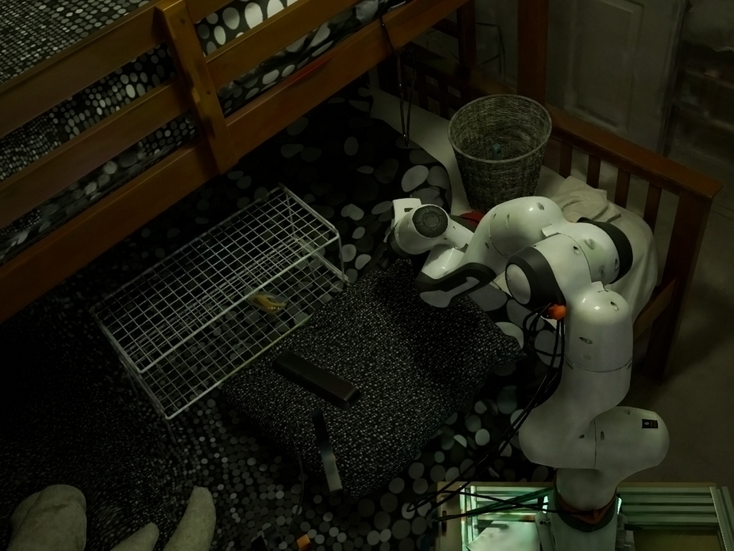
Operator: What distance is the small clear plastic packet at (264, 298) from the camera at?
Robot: 1.99 m
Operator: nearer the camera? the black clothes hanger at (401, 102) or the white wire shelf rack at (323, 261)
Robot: The black clothes hanger
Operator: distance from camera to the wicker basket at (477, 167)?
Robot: 2.17 m
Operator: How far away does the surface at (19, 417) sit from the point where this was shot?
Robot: 2.08 m
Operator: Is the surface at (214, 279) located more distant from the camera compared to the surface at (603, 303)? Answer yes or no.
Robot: Yes
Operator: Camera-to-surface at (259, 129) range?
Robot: 1.69 m
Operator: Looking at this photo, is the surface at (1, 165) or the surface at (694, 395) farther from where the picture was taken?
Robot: The surface at (694, 395)
